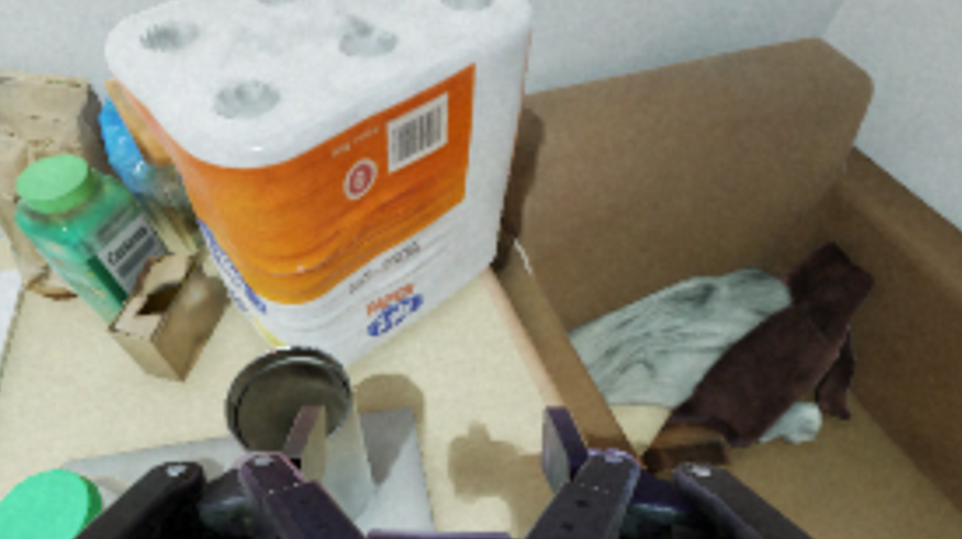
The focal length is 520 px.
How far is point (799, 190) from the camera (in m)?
0.862
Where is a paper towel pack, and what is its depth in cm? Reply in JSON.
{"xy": [320, 180], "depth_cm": 37.9}
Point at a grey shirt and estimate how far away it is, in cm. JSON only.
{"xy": [620, 351], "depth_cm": 84.0}
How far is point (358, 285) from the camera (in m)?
0.498
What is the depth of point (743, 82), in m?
0.754
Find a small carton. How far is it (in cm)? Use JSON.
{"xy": [152, 330], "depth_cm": 51.4}
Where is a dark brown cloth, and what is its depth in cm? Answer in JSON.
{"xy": [809, 334], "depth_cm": 82.1}
